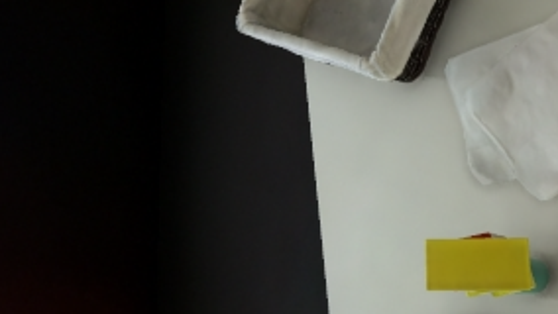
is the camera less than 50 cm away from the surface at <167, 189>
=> no
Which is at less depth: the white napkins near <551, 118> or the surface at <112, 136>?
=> the white napkins near <551, 118>
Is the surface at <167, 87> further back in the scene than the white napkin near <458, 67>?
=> yes
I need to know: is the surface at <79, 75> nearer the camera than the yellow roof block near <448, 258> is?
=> no
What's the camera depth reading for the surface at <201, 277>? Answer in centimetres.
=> approximately 105.3 cm
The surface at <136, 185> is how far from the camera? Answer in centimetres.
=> approximately 112.1 cm
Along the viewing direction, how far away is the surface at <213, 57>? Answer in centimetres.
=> approximately 113.5 cm
